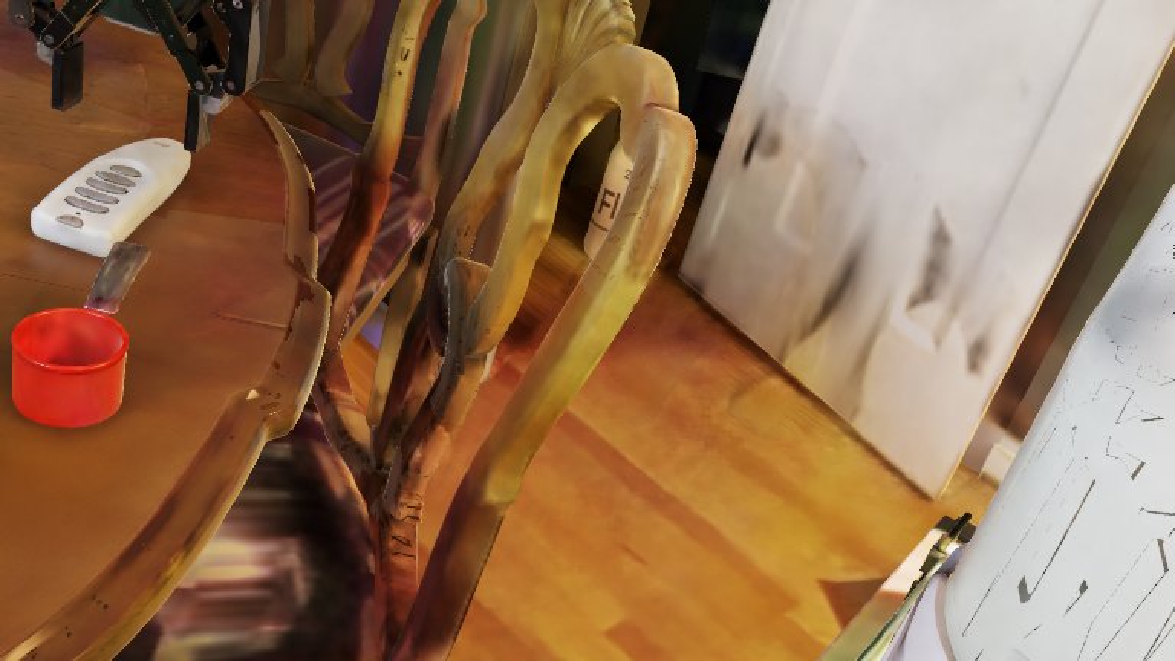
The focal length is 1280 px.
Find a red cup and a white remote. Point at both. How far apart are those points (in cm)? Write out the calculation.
Red cup: pixel (78, 361), depth ≈ 64.0 cm
White remote: pixel (118, 202), depth ≈ 74.8 cm
Gap across the image ≈ 9.2 cm
Depth gap = 74.8 - 64.0 = 10.8 cm
Total distance = √(gap across the image² + depth gap²) = √(9.2² + 10.8²) = 14.2 cm
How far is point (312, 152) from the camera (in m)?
1.562
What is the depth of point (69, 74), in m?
0.746
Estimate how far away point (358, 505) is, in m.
1.066
